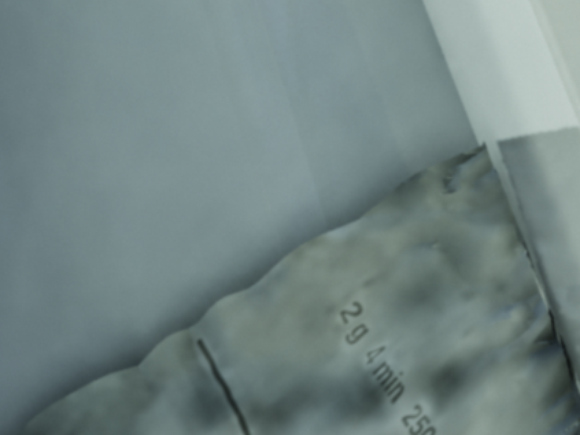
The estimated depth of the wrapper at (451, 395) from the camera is 31 inches.
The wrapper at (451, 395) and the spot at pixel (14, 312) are 4 inches apart.
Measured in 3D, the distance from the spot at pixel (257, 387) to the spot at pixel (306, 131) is 3 inches.
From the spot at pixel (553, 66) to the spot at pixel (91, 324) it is 5 inches.
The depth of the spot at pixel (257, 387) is 31 inches.
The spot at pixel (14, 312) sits 32 inches from the camera.
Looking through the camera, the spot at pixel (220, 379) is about 31 inches away.
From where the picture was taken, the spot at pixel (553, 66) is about 29 inches away.
